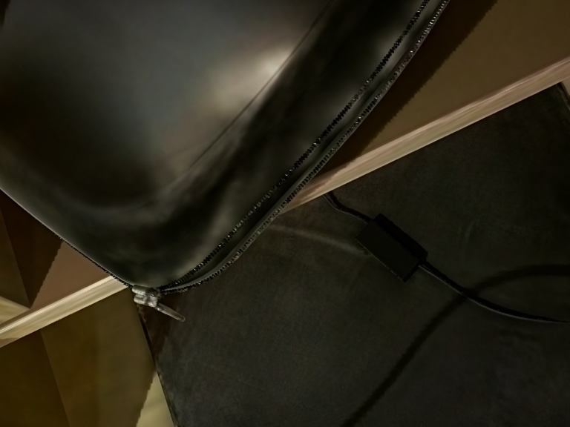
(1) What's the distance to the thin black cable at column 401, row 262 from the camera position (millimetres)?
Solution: 1007mm
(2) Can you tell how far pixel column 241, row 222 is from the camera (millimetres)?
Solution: 477mm
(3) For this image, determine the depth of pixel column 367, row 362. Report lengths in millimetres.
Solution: 1005mm
